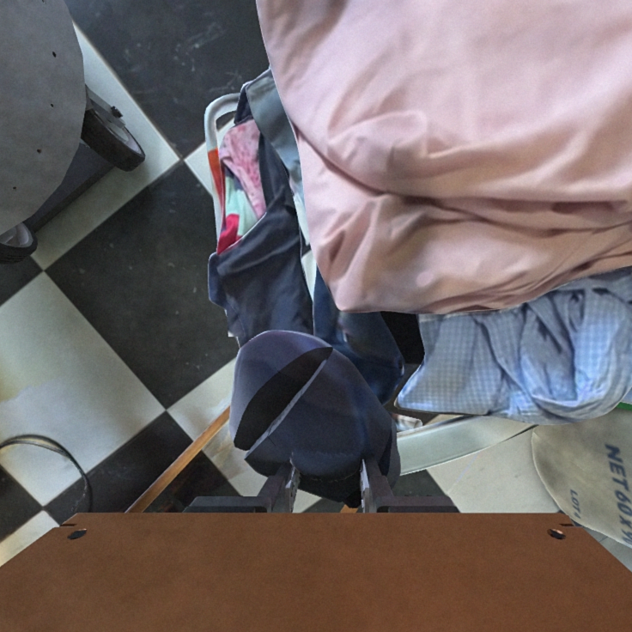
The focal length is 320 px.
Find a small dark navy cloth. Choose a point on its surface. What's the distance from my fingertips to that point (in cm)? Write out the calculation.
Where the fingertips would meet: at (330, 464), depth ≈ 18.3 cm
Small dark navy cloth: at (331, 400), depth ≈ 17.8 cm
Ahead = object depth − fingertip depth = 17.8 − 18.3 = -0.5 cm
Right of the fingertips ≈ 0.1 cm
Down from the fingertips ≈ -3.6 cm
Distance = √(ahead² + right² + down²) = √((-0.5)² + 0.1² + (-3.6)²) = 3.6 cm
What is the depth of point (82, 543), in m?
0.088
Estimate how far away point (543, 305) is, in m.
0.288
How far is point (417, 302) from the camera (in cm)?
25.6
